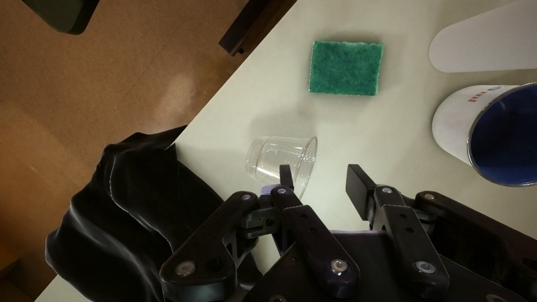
(1) how much do i slide the jaws over and up or down so they're lined up on pixel (272, 41)
[A] left: 3.1 cm, up: 10.7 cm [B] right: 3.1 cm, up: 10.7 cm [C] right: 3.1 cm, down: 10.7 cm [D] left: 3.1 cm, down: 10.7 cm
Solution: A
(2) To point the jaws dead-on at the green sponge, how much should they move horizontally and vertically in the gripper frame?
[A] right: 5.9 cm, up: 8.1 cm [B] right: 5.9 cm, down: 8.1 cm [C] left: 5.9 cm, up: 8.1 cm [D] left: 5.9 cm, down: 8.1 cm
Solution: A
(3) With 7 cm more along my pointing direction, would I still be short of pixel (331, 9)?
[A] No [B] Yes
Solution: B
(4) How far left or right, up or down, and forward or back must the fingertips move to reach pixel (498, 197)?
[A] right: 27.4 cm, down: 9.0 cm, forward: 12.8 cm [B] left: 27.4 cm, up: 9.0 cm, forward: 12.8 cm [C] right: 27.4 cm, up: 9.0 cm, forward: 12.8 cm [D] left: 27.4 cm, down: 9.0 cm, forward: 12.8 cm
Solution: A
(5) Relative to the gripper, is pixel (331, 9) on the left?
[A] No [B] Yes
Solution: A
(6) Please estimate how far the green sponge lies ahead of the gripper tips along its pointing axis.
[A] 26.6 cm [B] 47.6 cm [C] 14.8 cm
Solution: C
(7) How far forward of the tool tip is pixel (272, 41), along the tool axis?
[A] 63.3 cm [B] 117.3 cm [C] 18.4 cm [D] 34.1 cm
Solution: C
